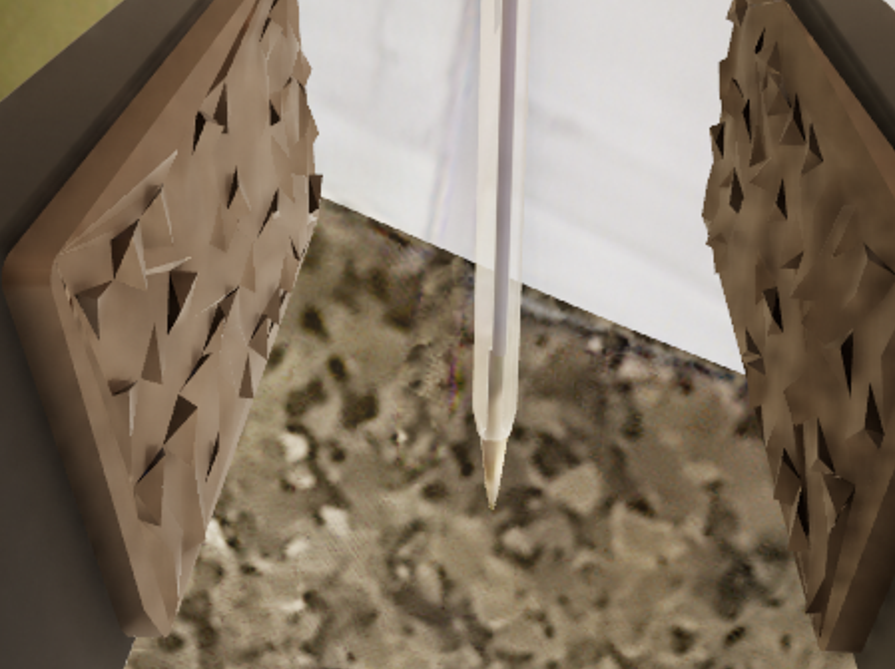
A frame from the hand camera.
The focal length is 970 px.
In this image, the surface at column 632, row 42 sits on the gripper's right.
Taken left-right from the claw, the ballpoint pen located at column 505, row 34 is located 3 millimeters to the left.
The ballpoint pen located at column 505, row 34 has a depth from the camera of 153 millimeters.
